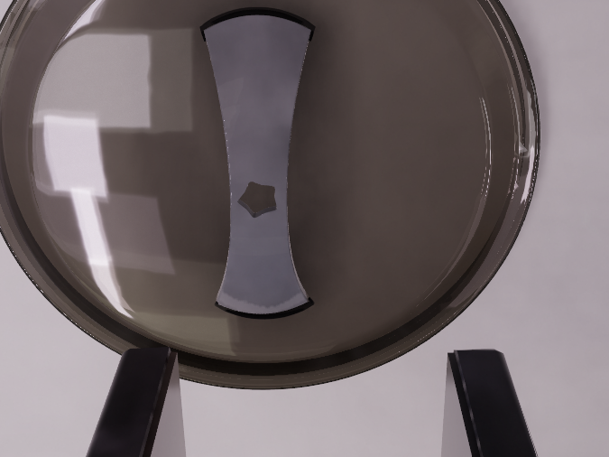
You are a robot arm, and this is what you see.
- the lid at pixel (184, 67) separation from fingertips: 7.0 centimetres
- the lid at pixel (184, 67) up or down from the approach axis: up
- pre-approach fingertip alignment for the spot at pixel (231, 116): 1.5 centimetres to the left and 2.2 centimetres up
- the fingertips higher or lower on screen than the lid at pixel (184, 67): lower
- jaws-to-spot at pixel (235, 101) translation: 1.4 centimetres to the left, 2.5 centimetres up and 5.3 centimetres forward
